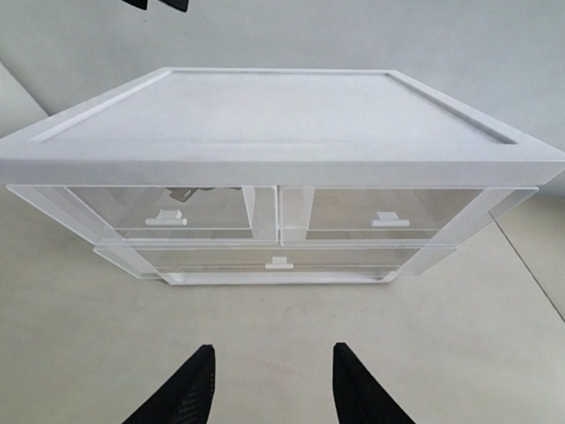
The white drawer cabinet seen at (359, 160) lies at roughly 0.101 m from the camera.
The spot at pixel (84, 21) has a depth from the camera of 0.428 m.
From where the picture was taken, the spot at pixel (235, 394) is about 0.204 m away.
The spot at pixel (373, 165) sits 0.103 m from the camera.
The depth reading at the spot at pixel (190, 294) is 0.278 m.
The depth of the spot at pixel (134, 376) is 0.216 m.
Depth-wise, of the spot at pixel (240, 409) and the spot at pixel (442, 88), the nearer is the spot at pixel (240, 409).
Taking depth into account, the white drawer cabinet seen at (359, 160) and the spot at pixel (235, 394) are 0.276 m apart.
